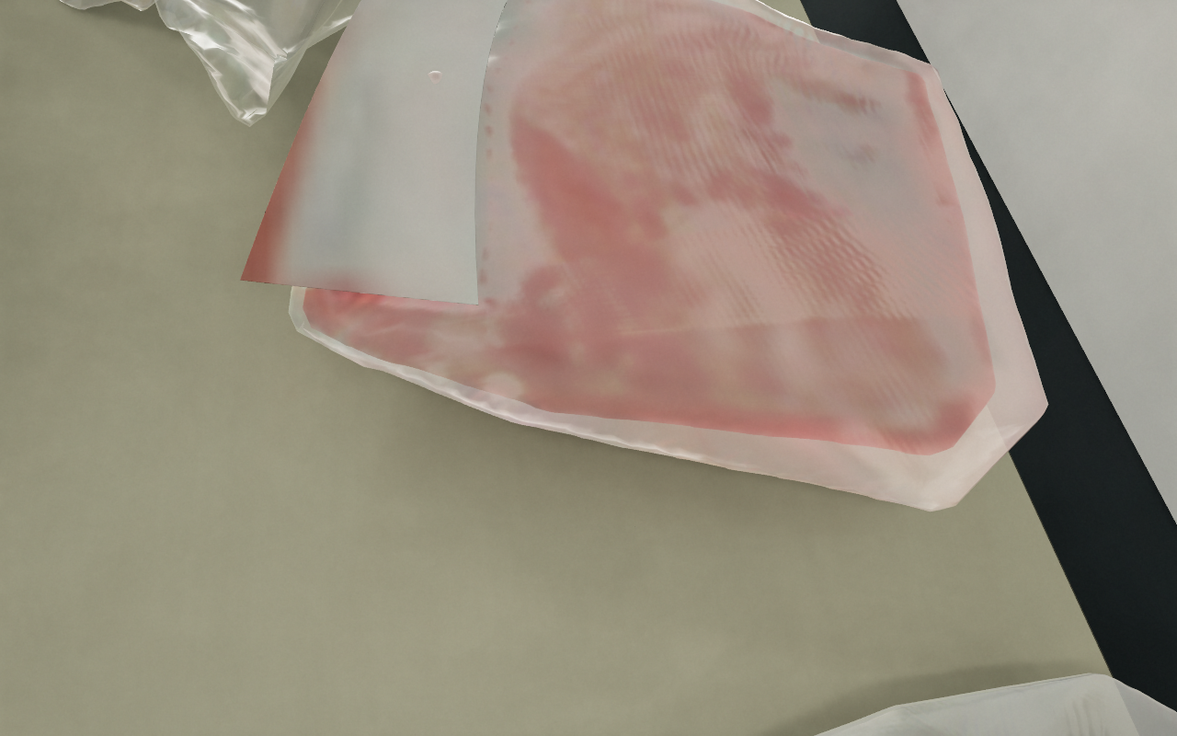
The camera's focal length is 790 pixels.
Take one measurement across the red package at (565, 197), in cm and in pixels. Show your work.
Physical size ≈ 23.0 cm
Opposite edges: (293, 141), (1012, 291)
Size in pixels = sqrt((1012 - 293)^2 + (291 - 141)^2) = 734 px
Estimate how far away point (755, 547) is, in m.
0.272
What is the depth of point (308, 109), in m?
0.227
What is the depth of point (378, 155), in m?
0.222
